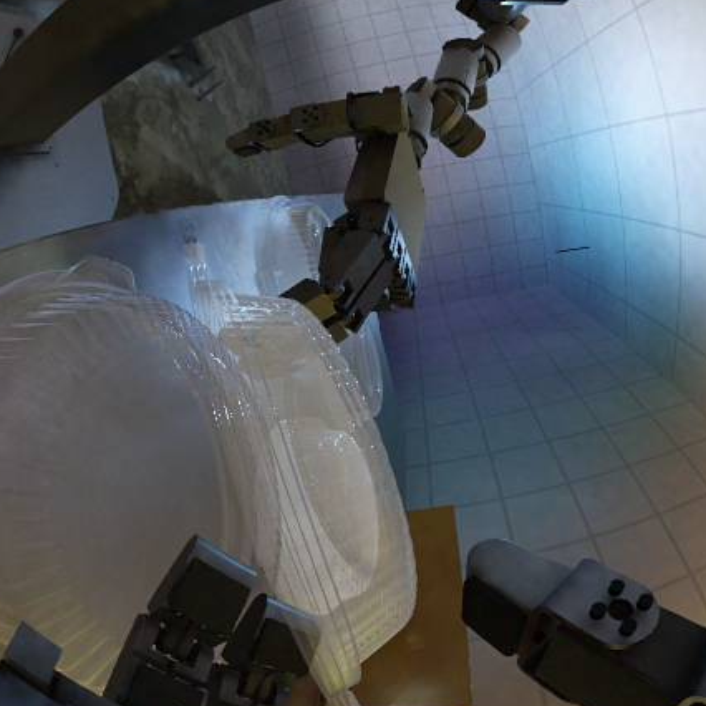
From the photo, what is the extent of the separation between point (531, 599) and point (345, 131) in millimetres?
333

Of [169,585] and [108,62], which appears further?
[108,62]

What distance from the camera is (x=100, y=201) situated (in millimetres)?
642

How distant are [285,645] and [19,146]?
808 millimetres

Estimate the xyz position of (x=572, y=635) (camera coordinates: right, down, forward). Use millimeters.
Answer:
(46, 61, 53)

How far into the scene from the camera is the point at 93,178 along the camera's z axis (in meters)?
0.617

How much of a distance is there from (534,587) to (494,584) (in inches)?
0.40

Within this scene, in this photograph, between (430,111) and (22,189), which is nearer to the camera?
(430,111)

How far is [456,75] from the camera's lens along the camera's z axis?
42.4cm

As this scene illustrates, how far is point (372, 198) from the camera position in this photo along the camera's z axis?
10.33 inches

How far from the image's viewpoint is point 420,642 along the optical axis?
0.360 m

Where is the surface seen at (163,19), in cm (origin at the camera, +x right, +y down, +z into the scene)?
(-25.3, -42.9, 29.7)

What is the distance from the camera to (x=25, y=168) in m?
0.435

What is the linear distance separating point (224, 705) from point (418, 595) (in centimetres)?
43.6

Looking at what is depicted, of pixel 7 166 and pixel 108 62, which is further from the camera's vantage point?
pixel 7 166

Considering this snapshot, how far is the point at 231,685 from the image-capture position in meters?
0.078

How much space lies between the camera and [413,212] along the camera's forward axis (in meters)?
0.343
